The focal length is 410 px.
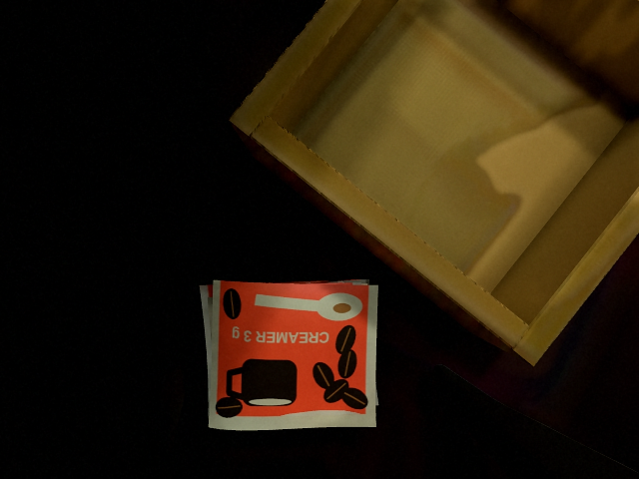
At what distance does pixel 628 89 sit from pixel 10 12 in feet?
0.851

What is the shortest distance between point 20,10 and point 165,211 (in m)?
0.109

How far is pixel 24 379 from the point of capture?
0.176 metres

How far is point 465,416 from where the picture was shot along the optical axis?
0.116 meters

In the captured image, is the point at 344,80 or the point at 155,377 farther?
the point at 344,80

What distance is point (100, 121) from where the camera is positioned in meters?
0.179

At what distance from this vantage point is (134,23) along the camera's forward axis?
0.180 m

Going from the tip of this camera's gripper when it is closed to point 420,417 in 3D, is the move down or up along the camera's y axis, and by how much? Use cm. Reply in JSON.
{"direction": "down", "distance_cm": 2.7}

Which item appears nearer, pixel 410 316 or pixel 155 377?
pixel 155 377

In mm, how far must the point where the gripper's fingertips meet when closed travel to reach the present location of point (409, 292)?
60

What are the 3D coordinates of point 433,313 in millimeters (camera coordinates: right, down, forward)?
(50, 32, 179)

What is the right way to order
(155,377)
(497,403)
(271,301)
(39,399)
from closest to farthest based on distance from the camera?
(497,403) → (155,377) → (271,301) → (39,399)

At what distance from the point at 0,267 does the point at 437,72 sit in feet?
0.664

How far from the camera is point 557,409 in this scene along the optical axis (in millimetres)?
179

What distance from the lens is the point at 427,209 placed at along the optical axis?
0.541ft

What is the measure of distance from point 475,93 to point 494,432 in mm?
127

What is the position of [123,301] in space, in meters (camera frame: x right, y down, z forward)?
(-0.085, 0.027, 0.178)

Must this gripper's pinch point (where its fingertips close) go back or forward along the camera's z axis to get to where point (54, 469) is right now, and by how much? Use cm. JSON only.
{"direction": "back", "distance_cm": 6.8}

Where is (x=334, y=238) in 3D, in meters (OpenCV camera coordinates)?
(0.007, -0.001, 0.179)

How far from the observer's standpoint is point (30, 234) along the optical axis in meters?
0.178

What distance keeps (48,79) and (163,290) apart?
105 millimetres

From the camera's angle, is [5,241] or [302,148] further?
[5,241]

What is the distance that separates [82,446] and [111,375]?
0.098 m

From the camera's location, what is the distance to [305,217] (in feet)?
0.588

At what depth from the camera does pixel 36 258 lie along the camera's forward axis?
0.178m

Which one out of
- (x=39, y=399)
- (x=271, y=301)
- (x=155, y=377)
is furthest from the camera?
(x=39, y=399)

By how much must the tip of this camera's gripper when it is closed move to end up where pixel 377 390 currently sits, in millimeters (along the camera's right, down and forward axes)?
(29, 15, 30)
